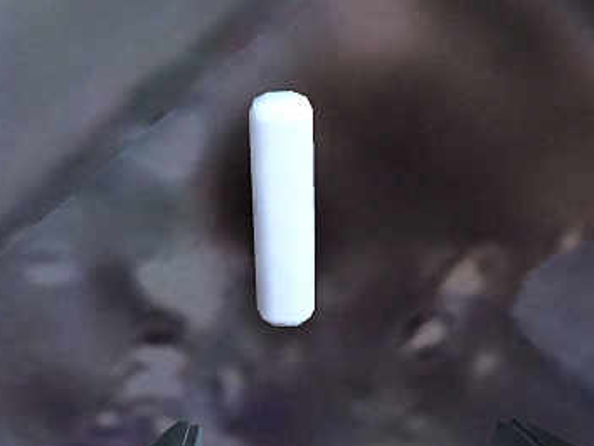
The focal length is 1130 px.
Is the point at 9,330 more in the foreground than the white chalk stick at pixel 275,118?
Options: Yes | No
No
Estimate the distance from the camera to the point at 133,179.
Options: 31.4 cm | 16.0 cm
16.0 cm
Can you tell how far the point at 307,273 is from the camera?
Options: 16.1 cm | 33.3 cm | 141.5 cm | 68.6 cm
16.1 cm
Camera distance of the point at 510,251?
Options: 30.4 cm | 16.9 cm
16.9 cm
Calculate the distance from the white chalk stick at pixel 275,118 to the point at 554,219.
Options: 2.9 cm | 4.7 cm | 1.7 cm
4.7 cm
